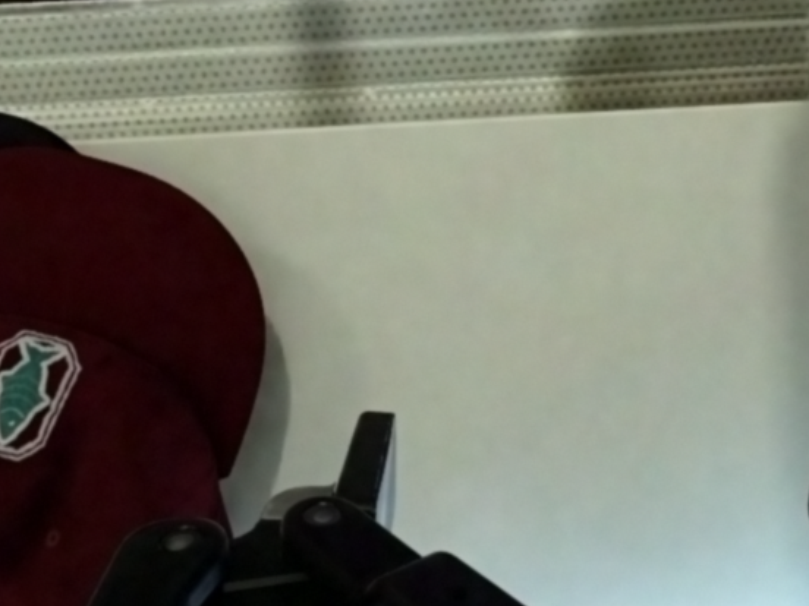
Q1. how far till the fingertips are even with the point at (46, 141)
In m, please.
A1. 0.219 m

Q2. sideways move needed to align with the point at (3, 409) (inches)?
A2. Left: 8.6 in

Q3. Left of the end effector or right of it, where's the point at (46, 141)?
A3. Left

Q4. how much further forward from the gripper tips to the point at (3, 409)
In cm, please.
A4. 13.5 cm

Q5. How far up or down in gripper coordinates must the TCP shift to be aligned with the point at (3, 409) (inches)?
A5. Down: 2.1 in

